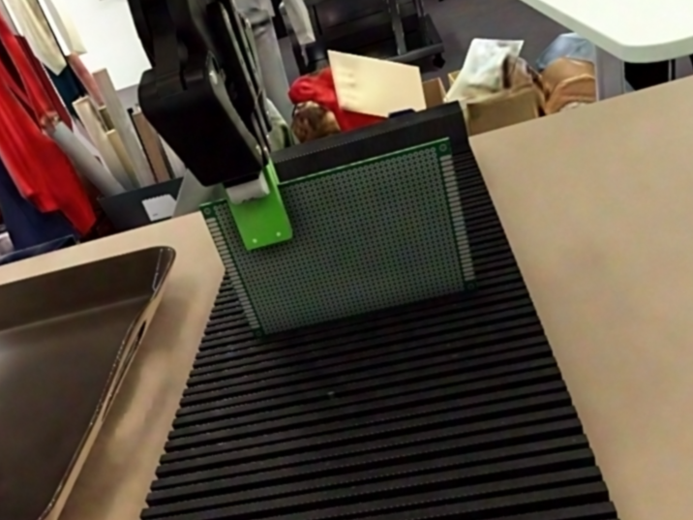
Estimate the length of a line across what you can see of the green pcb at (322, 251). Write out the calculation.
Real size ≈ 12.0 cm
Opposite edges: (228, 277), (463, 213)
Size in the image = √((463 − 228)² + (277 − 213)²) = 244 px
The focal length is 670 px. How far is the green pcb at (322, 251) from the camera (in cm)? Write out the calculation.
Depth = focal length × real size / size in the image = 670 × 12.0 / 244 = 33.0 cm
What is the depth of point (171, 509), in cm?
27.2
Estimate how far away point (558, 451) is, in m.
0.240
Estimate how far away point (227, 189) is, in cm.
29.5
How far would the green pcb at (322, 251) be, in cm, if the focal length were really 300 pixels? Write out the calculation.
Depth = focal length × real size / size in the image = 300 × 12.0 / 244 = 14.8 cm
